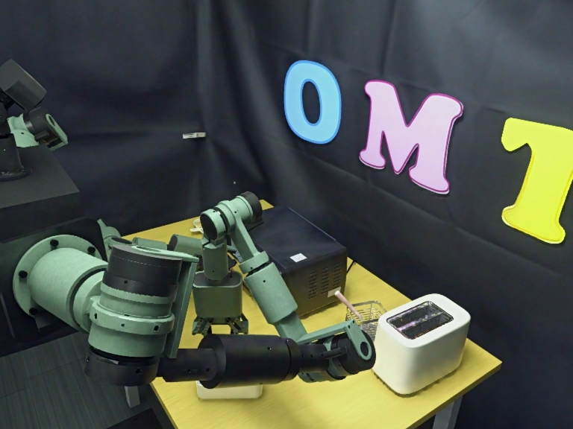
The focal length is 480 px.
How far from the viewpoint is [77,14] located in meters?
1.86

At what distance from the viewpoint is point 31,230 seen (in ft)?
2.41

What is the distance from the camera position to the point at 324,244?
1.39 metres

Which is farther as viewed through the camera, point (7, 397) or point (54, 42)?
point (7, 397)

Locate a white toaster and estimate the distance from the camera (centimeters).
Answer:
(412, 331), 115.0 centimeters

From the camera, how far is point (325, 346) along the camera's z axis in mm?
803

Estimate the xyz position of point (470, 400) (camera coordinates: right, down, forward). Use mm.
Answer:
(645, 653, 1672)

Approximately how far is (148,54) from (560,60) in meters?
1.56

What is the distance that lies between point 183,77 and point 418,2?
1.14 metres

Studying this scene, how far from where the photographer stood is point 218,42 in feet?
6.75

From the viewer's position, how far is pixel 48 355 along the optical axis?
2.26 metres

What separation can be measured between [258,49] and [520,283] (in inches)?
50.77

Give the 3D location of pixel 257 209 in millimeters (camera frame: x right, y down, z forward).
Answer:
(-53, -9, 873)

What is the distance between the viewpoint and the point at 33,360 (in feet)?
7.31

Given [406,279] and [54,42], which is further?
[54,42]

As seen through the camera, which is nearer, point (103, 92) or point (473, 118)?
point (473, 118)

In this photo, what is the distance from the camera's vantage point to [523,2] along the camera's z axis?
44.05 inches

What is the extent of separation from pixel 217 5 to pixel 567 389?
6.140ft
